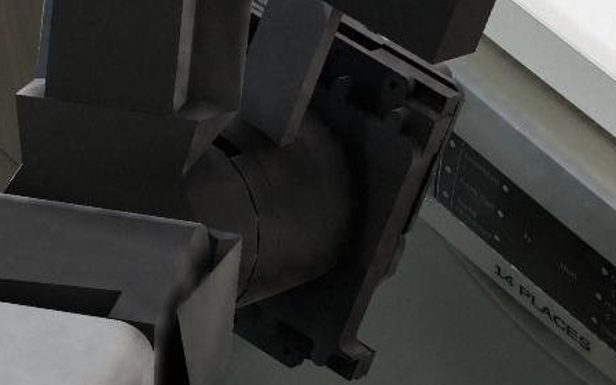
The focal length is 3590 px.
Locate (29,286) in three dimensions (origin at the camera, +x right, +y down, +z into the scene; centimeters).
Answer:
(-7.0, 2.4, 89.9)

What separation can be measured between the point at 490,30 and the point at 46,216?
0.44m

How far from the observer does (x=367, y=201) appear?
1053mm

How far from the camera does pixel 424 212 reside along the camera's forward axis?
141.4 centimetres

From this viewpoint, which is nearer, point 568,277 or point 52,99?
point 52,99

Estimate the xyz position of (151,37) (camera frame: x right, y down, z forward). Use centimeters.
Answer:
(-4.1, -4.1, 94.2)

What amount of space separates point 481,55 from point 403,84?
0.998 ft

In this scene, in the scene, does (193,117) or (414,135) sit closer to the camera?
(193,117)

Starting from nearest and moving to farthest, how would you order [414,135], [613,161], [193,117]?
[193,117] → [414,135] → [613,161]

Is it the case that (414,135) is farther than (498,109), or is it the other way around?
(498,109)

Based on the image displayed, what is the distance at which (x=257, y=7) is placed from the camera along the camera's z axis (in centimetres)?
107.3

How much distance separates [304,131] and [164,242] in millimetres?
137

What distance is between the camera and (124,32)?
37.10 inches

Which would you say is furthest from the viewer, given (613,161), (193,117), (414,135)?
(613,161)

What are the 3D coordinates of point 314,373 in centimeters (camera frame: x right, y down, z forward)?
(0.3, 8.4, 167.6)

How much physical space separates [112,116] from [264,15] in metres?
0.09

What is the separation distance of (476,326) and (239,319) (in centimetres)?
39.2

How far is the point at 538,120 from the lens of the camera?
133.1 centimetres

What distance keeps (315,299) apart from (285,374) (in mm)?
648

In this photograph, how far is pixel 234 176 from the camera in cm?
100.4

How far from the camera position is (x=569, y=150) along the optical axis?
4.340 feet

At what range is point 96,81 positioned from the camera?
37.29 inches

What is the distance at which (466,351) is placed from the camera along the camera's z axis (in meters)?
1.50
